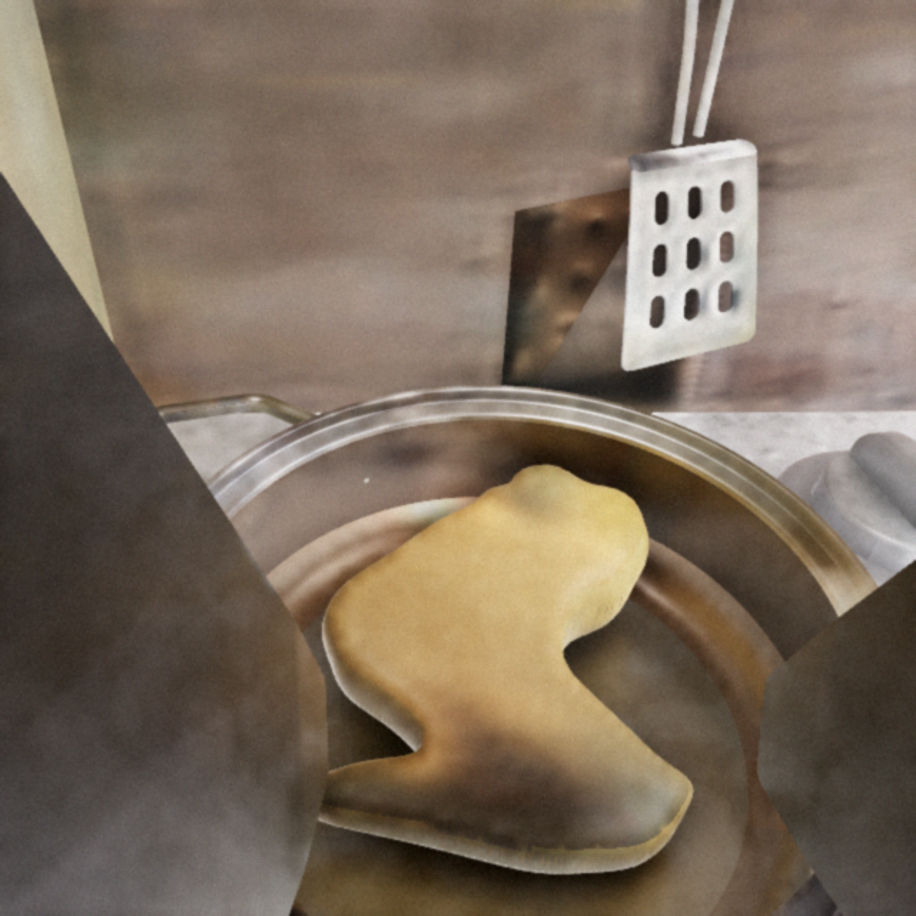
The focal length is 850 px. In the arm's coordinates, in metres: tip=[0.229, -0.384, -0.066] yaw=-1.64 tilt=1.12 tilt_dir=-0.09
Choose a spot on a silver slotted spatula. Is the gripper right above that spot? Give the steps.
Silver slotted spatula: at (679, 334)
Where the gripper would land: (526, 817)
Offset right in the picture ≈ 0.039 m
Offset up in the picture ≈ 0.107 m
Picture right, in the arm's axes = (cos(yaw), sin(yaw)) = (cos(-1.64), sin(-1.64)) = (-0.069, -0.998)
Picture up, in the arm's axes = (-sin(yaw), cos(yaw)) = (0.998, -0.069)
Move = offset right × picture right + offset up × picture up = 0.039 × (-0.069, -0.998) + 0.107 × (0.998, -0.069) = (0.104, -0.046) m
Goal = tip + move = (0.229, -0.384) + (0.104, -0.046) = (0.333, -0.430) m
Length of the move = √(0.104² + (-0.046)²) = 0.114 m
Lined up (within 0.02 m)? 0.114 ≥ 0.02, so no
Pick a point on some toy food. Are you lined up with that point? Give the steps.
Toy food: at (467, 636)
Where the gripper would land: (526, 817)
Offset right in the picture ≈ -0.007 m
Offset up in the picture ≈ 0.024 m
Picture right, in the arm's axes = (cos(yaw), sin(yaw)) = (cos(-1.64), sin(-1.64)) = (-0.069, -0.998)
Picture up, in the arm's axes = (-sin(yaw), cos(yaw)) = (0.998, -0.069)
Move = offset right × picture right + offset up × picture up = -0.007 × (-0.069, -0.998) + 0.024 × (0.998, -0.069) = (0.024, 0.005) m
Goal = tip + move = (0.229, -0.384) + (0.024, 0.005) = (0.253, -0.379) m
Length of the move = √(0.024² + 0.005²) = 0.025 m
Lined up (within 0.02 m)? 0.025 ≥ 0.02, so no
